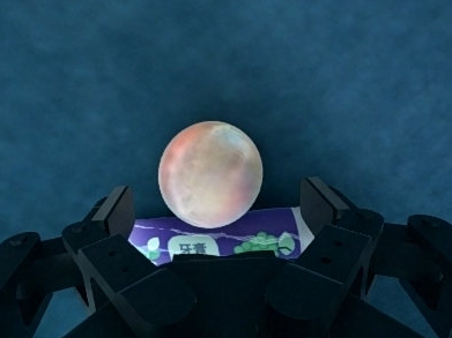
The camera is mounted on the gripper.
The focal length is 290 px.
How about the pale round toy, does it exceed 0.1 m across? Nope.
